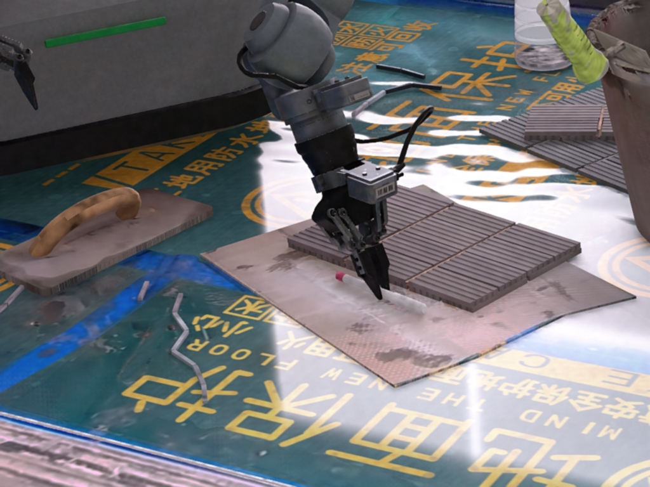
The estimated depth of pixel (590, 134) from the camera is 272 cm.
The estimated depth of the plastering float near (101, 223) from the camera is 259 cm.
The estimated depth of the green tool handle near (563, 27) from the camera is 224 cm.
